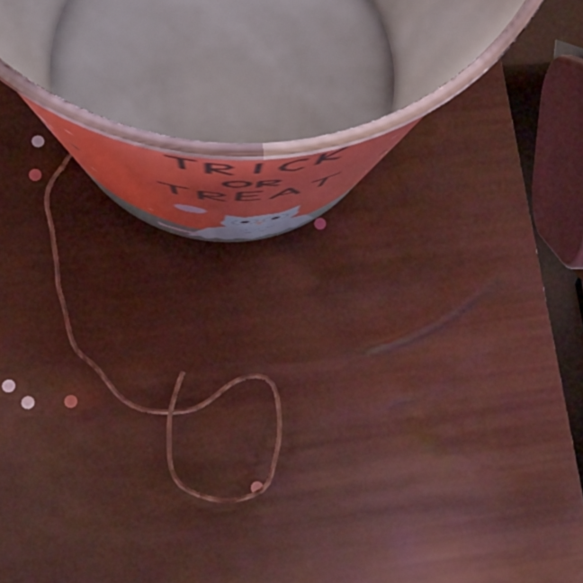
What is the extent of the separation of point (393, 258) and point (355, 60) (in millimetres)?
78

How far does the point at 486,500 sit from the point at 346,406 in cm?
6.3

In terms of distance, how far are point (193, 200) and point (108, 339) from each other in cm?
8.7

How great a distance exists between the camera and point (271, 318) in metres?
0.31

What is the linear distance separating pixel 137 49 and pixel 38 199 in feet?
0.22

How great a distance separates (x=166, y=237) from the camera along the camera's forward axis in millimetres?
310

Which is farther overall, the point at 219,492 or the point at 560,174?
the point at 219,492

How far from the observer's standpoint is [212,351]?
0.30m

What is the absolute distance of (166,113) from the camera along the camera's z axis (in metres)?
0.31

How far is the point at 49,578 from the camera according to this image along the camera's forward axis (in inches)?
11.04

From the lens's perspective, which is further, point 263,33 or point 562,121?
point 263,33

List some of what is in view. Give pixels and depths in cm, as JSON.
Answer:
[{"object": "brown string", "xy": [51, 229], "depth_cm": 30.3}]

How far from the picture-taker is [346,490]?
0.30 meters

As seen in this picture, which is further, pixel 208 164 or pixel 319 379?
pixel 319 379

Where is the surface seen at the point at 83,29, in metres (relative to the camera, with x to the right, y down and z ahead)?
(-0.078, -0.098, 0.311)

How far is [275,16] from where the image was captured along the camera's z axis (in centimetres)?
32.0

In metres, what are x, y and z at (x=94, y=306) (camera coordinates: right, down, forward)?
(-0.072, 0.006, 0.302)

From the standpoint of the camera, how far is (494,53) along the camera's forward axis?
18.5 cm
